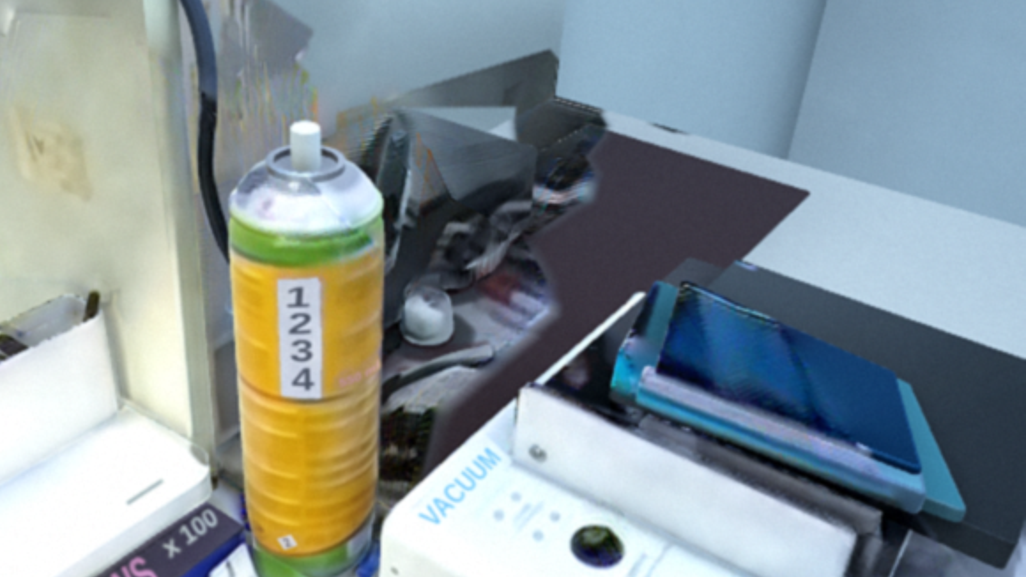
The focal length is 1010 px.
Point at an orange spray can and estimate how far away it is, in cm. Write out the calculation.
Pixel: (308, 370)
Endpoints: (235, 352), (381, 352)
Size in pixels = 381 - 235 = 146 px
Actual size ≈ 6.3 cm
Distance = focal length × actual size / size in pixels = 1010 × 6.3 / 146 = 43.6 cm
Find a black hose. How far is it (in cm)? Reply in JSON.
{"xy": [191, 2], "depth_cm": 40.9}
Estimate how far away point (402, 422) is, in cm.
60.5
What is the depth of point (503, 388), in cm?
64.0
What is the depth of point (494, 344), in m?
0.68
